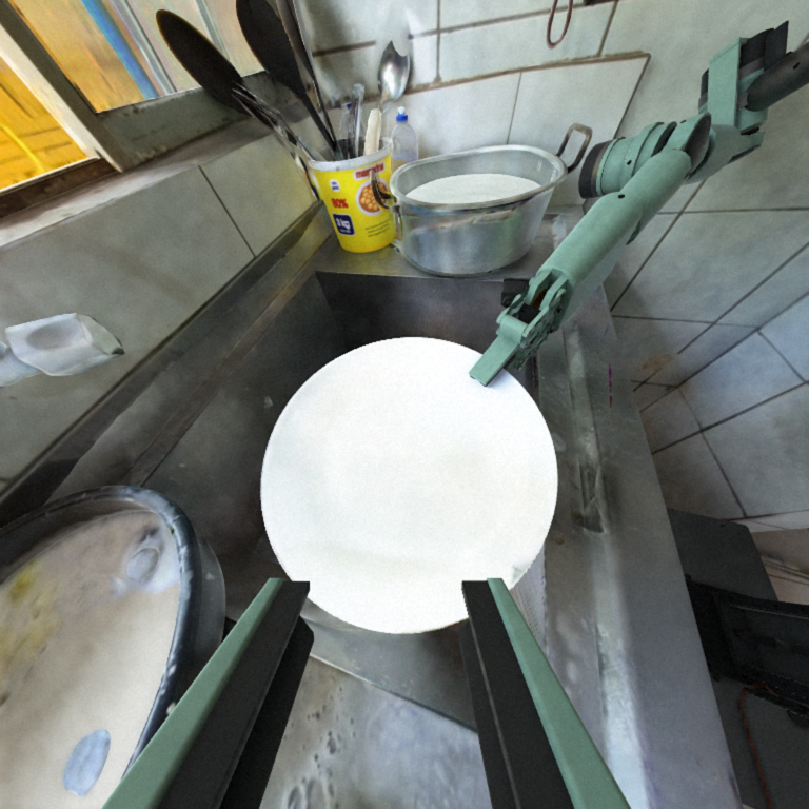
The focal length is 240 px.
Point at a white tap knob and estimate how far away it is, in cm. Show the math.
Pixel: (70, 342)
Opposite edges: (58, 315), (72, 374)
Apparent size = sqrt((72 - 58)^2 + (374 - 315)^2) = 61 px
Actual size: about 4.9 cm
Distance = focal length * actual size / apparent size = 240 * 4.9 / 61 = 19.3 cm
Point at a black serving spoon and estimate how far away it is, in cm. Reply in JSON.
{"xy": [257, 26], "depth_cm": 43.8}
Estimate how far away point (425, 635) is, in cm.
36.1
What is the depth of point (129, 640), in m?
0.198
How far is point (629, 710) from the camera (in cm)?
17.5
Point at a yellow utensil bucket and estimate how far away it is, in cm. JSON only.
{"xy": [342, 204], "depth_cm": 51.9}
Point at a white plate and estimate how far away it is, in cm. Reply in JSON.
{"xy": [377, 425], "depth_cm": 25.5}
